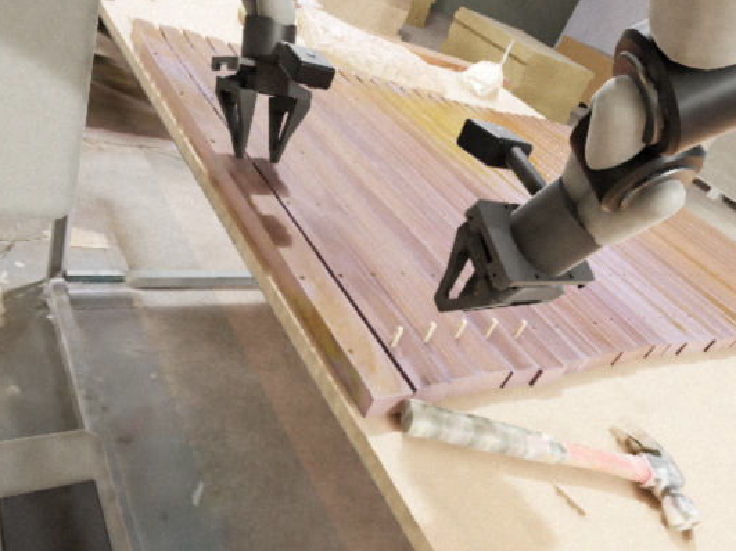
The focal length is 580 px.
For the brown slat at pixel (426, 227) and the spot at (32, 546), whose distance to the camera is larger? That's the spot at (32, 546).
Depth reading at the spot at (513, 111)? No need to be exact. Somewhere near 1.67 m.
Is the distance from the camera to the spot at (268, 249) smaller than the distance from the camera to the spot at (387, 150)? Yes
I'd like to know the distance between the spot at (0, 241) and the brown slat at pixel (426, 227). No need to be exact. The distance is about 1.52 m.
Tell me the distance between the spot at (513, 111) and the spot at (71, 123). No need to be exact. Best guess: 1.42 m.
